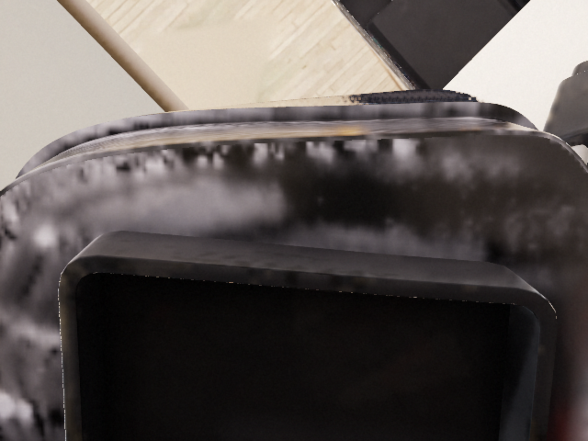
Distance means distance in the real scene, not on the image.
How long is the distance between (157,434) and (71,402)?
1.7 centimetres

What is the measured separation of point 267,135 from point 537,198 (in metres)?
0.039

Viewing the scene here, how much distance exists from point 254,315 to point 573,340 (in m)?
0.046

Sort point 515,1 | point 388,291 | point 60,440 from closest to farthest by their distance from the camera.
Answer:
point 388,291 < point 60,440 < point 515,1

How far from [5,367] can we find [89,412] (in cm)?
2.1

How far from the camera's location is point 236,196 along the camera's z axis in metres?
0.099

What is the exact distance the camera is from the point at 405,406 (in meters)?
0.100

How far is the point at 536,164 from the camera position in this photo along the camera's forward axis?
0.095 meters

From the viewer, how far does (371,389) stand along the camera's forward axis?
0.099m

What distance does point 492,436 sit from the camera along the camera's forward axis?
100 millimetres

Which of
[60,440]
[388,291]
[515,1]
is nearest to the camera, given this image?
[388,291]

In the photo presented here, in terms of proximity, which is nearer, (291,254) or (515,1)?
(291,254)

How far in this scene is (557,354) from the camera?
0.100 m

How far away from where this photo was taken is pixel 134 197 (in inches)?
3.97

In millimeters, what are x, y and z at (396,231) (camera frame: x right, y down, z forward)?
(15, 2, 98)

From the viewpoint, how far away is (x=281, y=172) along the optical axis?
3.86 inches

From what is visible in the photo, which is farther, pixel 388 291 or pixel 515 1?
pixel 515 1

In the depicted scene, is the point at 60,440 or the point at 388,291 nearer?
the point at 388,291

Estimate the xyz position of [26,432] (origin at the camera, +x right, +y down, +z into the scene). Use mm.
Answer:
(-42, 33, 109)

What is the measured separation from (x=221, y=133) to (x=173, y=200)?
0.043 ft

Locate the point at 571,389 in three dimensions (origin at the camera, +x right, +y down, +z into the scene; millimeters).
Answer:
(40, 25, 101)

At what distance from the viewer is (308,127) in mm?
108
